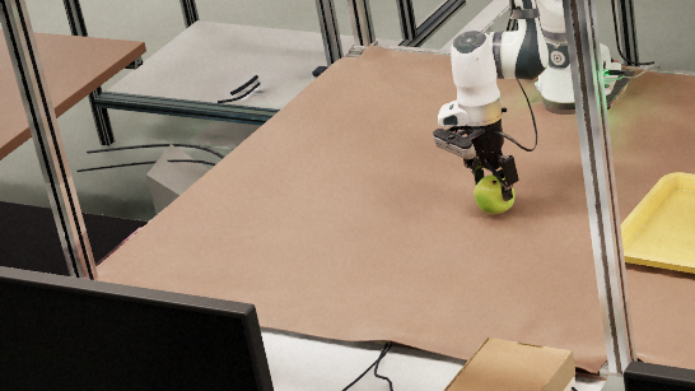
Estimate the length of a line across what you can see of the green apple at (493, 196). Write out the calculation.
Physical span ≈ 8.3 cm
Edges: (476, 185), (509, 207)
Apparent span = sqrt((509 - 476)^2 + (207 - 185)^2) = 40 px
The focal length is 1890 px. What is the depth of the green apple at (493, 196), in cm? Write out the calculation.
Depth = focal length * physical span / apparent span = 1890 * 8.3 / 40 = 392.2 cm
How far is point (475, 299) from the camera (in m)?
3.638
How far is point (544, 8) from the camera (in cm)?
418.5
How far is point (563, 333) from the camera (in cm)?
349.5
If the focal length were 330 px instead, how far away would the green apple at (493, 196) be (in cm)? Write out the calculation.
Depth = focal length * physical span / apparent span = 330 * 8.3 / 40 = 68.5 cm
